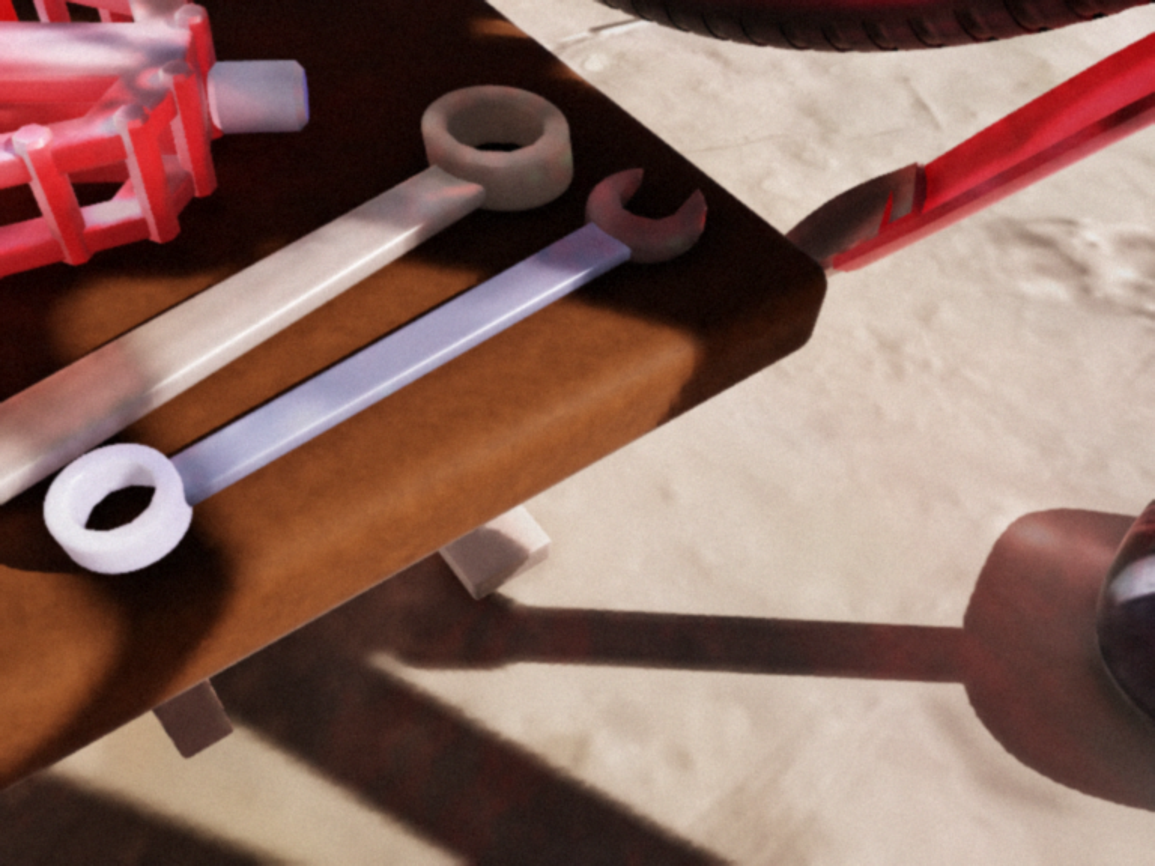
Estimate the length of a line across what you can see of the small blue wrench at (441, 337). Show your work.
True size: about 12.1 cm
Edges: (57, 541), (703, 198)
Size in pixels = sqrt((703 - 57)^2 + (541 - 198)^2) = 731 px
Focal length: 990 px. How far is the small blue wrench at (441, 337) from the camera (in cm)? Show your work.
Depth = focal length * true size / size in pixels = 990 * 12.1 / 731 = 16.4 cm
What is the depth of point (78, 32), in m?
0.171
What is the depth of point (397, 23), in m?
0.229
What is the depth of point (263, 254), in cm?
17.6
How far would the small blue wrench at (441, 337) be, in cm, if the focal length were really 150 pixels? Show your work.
Depth = focal length * true size / size in pixels = 150 * 12.1 / 731 = 2.5 cm
